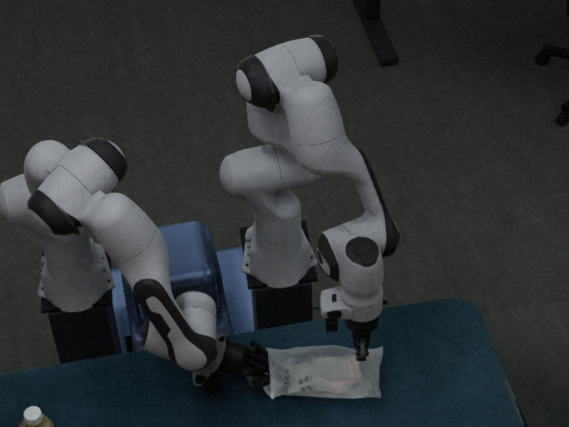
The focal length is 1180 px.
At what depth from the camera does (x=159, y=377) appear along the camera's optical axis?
2.701 metres

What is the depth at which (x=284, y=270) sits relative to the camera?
9.359ft

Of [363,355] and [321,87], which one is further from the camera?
[363,355]

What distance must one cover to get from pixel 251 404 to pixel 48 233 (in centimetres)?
59.5

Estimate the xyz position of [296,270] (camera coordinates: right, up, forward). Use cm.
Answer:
(3.0, -13.9, 287.2)

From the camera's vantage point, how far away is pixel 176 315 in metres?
2.377

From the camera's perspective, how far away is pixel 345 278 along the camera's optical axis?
2418mm

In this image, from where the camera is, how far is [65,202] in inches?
90.11

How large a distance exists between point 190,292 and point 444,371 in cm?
62.2

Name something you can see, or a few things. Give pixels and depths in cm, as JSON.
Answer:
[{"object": "translucent zip bag", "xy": [308, 368], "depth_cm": 260.7}]

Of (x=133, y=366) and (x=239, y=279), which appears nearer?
(x=133, y=366)

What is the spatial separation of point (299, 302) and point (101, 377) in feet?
1.743

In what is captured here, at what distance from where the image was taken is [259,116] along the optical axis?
8.327 ft

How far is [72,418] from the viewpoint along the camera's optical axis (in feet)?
8.622

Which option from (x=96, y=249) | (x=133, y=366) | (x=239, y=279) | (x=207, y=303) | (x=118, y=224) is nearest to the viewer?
(x=118, y=224)

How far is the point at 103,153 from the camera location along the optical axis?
2318 mm

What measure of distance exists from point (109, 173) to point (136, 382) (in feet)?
1.944

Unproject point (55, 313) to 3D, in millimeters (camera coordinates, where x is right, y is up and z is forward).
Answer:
(-549, -241, 2846)
